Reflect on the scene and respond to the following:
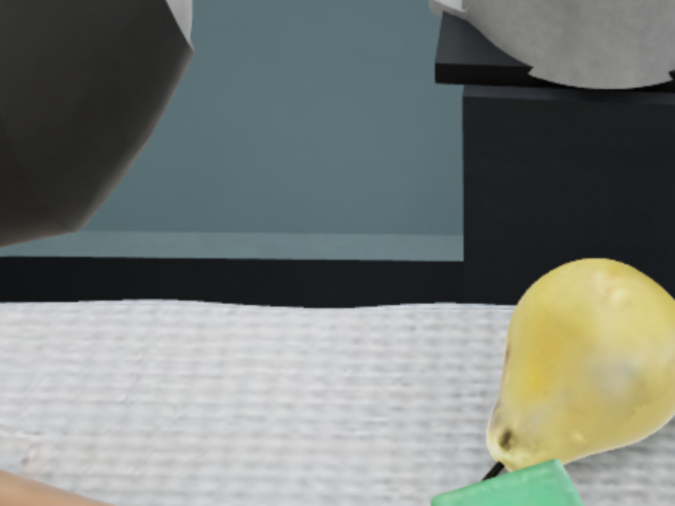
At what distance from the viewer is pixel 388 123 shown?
2003 millimetres

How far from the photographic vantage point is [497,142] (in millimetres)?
871

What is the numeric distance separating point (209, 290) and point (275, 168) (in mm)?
404

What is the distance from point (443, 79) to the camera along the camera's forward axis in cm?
86.0

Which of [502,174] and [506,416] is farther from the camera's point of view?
[502,174]

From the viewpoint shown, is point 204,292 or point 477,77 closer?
point 477,77

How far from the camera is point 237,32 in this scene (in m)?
2.158

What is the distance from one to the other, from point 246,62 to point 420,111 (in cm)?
24.7

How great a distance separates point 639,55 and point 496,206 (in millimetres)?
123

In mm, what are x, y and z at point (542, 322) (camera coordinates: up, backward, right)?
(-27, -639, 80)

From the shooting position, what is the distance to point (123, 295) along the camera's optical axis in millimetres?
1578

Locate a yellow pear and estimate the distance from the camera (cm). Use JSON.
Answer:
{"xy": [627, 340], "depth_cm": 62.4}

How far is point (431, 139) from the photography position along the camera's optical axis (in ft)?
6.479

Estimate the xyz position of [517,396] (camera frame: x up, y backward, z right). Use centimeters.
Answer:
(-5.6, -64.1, 7.1)

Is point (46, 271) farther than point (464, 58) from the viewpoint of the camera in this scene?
Yes

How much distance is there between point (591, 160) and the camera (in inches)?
34.28

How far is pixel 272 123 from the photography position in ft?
6.613

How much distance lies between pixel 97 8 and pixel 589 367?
0.411 meters
